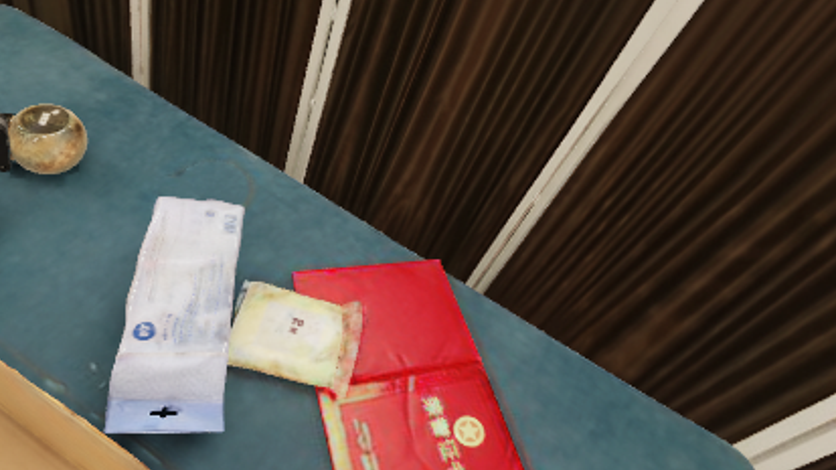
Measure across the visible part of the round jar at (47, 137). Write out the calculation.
Physical size ≈ 9.3 cm
Edges: (47, 103), (47, 173)
Apparent size = 173 - 103 = 70 px
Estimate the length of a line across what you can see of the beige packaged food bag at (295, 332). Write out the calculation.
Physical size ≈ 9.8 cm
Edges: (286, 378), (303, 295)
Apparent size = sqrt((303 - 286)^2 + (378 - 295)^2) = 85 px
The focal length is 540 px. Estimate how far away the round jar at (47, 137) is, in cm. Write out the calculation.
Depth = focal length * physical size / apparent size = 540 * 9.3 / 70 = 71.7 cm
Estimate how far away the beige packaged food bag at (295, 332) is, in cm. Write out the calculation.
Depth = focal length * physical size / apparent size = 540 * 9.8 / 85 = 62.3 cm
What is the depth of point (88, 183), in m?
0.733
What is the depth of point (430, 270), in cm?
77.0
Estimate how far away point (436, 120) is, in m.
1.053
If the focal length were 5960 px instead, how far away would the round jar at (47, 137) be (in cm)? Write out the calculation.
Depth = focal length * physical size / apparent size = 5960 * 9.3 / 70 = 791.8 cm
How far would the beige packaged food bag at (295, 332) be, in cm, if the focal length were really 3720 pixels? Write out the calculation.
Depth = focal length * physical size / apparent size = 3720 * 9.8 / 85 = 428.9 cm
